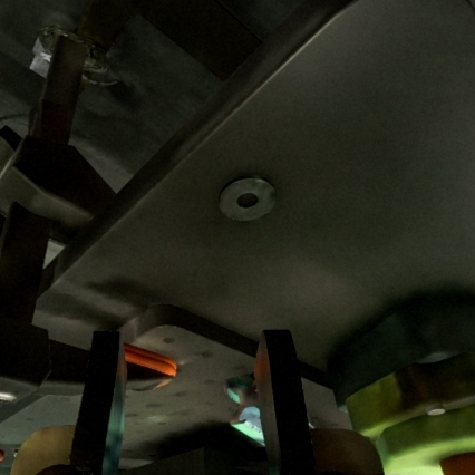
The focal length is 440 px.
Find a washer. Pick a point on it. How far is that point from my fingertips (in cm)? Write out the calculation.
Where the fingertips would meet: pixel (191, 345), depth ≈ 12.0 cm
Washer: pixel (230, 195), depth ≈ 14.6 cm
Ahead = object depth − fingertip depth = 14.6 − 12.0 = 2.6 cm
Right of the fingertips ≈ 1.4 cm
Down from the fingertips ≈ -4.6 cm
Distance = √(ahead² + right² + down²) = √(2.6² + 1.4² + (-4.6)²) = 5.5 cm
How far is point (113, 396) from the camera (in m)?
0.097
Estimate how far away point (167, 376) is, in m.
0.218
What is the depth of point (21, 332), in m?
0.177
